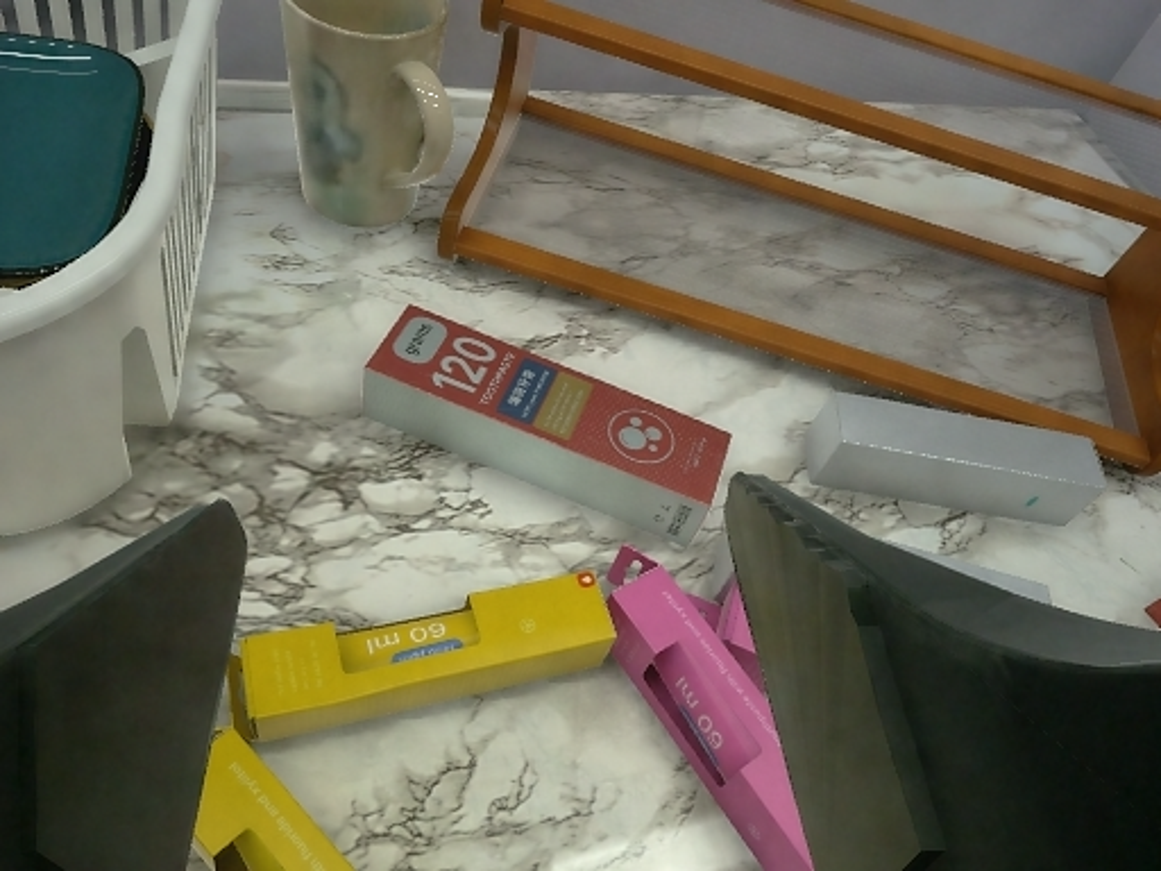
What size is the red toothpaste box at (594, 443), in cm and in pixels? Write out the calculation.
Real size ~ 19.5 cm
Endpoints: (373, 353), (716, 493)
Apparent size = sqrt((716 - 373)**2 + (493 - 353)**2) = 370 px
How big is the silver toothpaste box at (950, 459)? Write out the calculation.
Real size ~ 17.8 cm
Endpoints: (805, 434), (1108, 487)
Apparent size = sqrt((1108 - 805)**2 + (487 - 434)**2) = 308 px
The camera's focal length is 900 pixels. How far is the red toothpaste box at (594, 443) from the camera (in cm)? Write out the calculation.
Depth = focal length * real size / apparent size = 900 * 19.5 / 370 = 47.4 cm
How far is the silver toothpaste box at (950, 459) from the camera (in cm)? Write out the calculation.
Depth = focal length * real size / apparent size = 900 * 17.8 / 308 = 52.0 cm
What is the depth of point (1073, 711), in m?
0.063
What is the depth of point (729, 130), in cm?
76.1
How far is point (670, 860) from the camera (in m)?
0.391
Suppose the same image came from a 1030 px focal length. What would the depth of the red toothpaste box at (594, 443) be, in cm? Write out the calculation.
Depth = focal length * real size / apparent size = 1030 * 19.5 / 370 = 54.3 cm
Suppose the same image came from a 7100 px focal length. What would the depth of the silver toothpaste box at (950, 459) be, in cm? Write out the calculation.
Depth = focal length * real size / apparent size = 7100 * 17.8 / 308 = 410.3 cm
